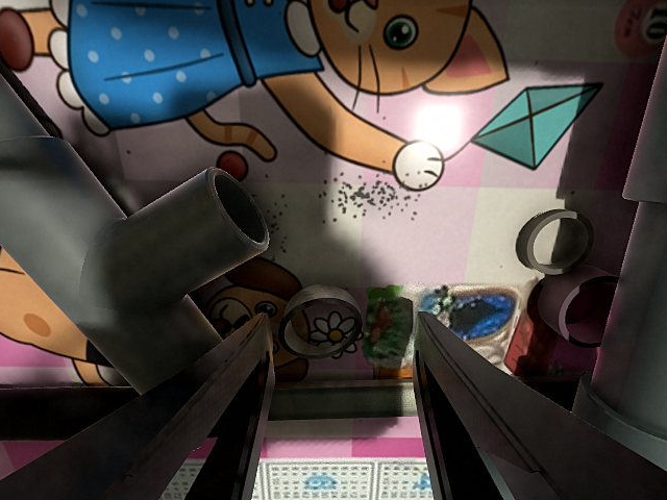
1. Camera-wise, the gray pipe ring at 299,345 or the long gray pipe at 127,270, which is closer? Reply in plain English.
The long gray pipe is closer.
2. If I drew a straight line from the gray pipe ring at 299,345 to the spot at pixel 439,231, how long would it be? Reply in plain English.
Approximately 0.064 m.
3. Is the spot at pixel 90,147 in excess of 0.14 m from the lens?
No
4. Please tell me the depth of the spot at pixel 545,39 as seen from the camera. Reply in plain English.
That's 0.080 m.
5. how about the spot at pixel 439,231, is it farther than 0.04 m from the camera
Yes
